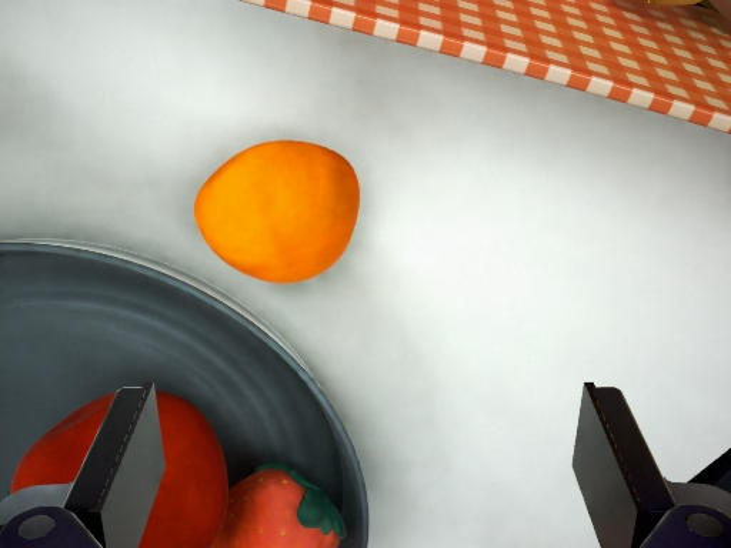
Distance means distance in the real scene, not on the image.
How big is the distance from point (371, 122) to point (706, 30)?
0.378 ft

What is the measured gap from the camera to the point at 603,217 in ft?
1.05

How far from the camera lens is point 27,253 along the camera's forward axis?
0.32 metres

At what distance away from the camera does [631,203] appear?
0.32m

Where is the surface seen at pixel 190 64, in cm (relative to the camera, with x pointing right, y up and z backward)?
(-6.3, 7.5, -29.6)

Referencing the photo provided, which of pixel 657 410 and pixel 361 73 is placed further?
pixel 657 410

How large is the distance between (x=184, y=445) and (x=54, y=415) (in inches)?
3.22

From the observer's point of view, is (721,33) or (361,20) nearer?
(361,20)

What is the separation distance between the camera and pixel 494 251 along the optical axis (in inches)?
12.84

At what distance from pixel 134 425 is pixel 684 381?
10.55 inches

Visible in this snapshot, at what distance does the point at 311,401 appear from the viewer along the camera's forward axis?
1.134ft

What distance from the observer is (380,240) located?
324 millimetres

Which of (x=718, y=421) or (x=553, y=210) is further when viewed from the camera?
(x=718, y=421)

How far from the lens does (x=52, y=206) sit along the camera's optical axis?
0.32 m

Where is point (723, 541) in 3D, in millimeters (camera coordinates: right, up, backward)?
(52, -39, -121)

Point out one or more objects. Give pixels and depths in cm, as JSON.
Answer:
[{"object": "orange fruit", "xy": [244, 221], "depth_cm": 27.1}]

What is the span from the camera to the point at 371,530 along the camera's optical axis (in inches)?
15.30

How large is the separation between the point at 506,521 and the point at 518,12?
249 mm
